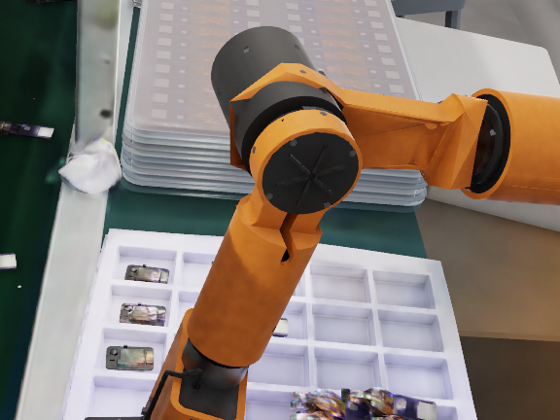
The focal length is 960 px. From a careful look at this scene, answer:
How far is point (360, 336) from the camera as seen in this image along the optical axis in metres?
0.858

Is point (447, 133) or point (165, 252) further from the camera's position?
point (165, 252)

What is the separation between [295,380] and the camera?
2.642ft

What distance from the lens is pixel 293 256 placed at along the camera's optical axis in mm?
455

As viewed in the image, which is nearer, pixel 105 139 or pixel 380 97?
pixel 380 97

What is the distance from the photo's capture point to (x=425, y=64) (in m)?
1.595

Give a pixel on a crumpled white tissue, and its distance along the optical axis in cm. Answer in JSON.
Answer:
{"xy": [96, 174], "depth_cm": 96.8}

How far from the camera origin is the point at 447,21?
2.306 meters

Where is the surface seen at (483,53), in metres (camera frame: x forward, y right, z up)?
(1.654, 0.348, 0.267)

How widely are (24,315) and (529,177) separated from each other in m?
0.499

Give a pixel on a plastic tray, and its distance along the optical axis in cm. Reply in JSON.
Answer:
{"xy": [217, 195], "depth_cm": 99.6}

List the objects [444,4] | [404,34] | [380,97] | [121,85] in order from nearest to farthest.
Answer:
[380,97] → [121,85] → [404,34] → [444,4]

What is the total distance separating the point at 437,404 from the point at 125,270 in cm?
30.5

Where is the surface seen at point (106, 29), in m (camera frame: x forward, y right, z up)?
(0.943, -0.171, 0.178)

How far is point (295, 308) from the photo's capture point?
34.20 inches

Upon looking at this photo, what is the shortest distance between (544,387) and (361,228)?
45.1 centimetres

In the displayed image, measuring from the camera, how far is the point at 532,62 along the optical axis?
1.651m

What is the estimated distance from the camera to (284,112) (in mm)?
450

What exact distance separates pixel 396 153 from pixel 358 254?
0.438 metres
